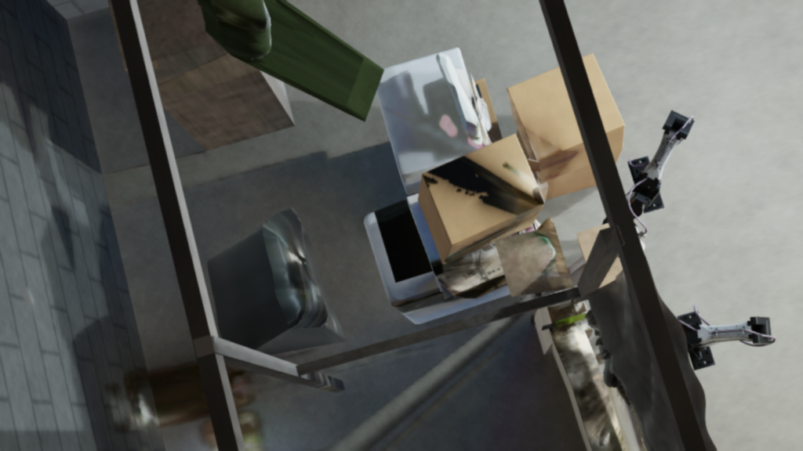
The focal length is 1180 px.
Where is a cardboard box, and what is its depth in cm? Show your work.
Location: (474, 189)
Endpoints: (426, 222), (533, 175)
Span in the image = √((533 - 426)² + (222 - 175)²) = 117 px
Actual span ≈ 46.5 cm
Distance from the camera = focal length · actual span / span in the image = 1180 · 46.5 / 117 = 469.0 cm
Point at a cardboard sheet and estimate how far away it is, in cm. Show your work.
Location: (539, 261)
Endpoints: (524, 233), (542, 292)
Span in the image = √((542 - 524)² + (292 - 233)²) = 62 px
Actual span ≈ 23.1 cm
Distance from the camera = focal length · actual span / span in the image = 1180 · 23.1 / 62 = 439.6 cm
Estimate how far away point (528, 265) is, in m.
4.365
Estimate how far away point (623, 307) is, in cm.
382.2
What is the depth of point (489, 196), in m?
4.307
